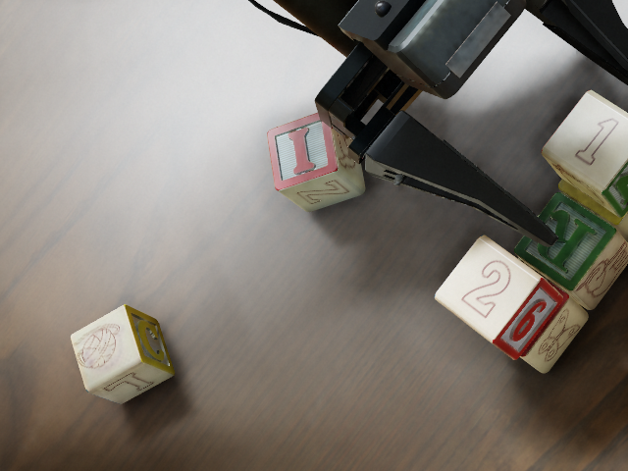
Along the camera's viewing axis, the white cube located at (117,340) is sixty-one centimetres out.
From the viewpoint of this photo, the number cube located at (516,296) is fifty-one centimetres away.
Relative to the camera, the surface at (627,177) sits at a depth of fifty-one centimetres.
The surface at (32,186) sits seventy centimetres from the camera.
A string stretched from the white cube located at (117,340) to the number cube located at (516,296) would measure nineteen centimetres.
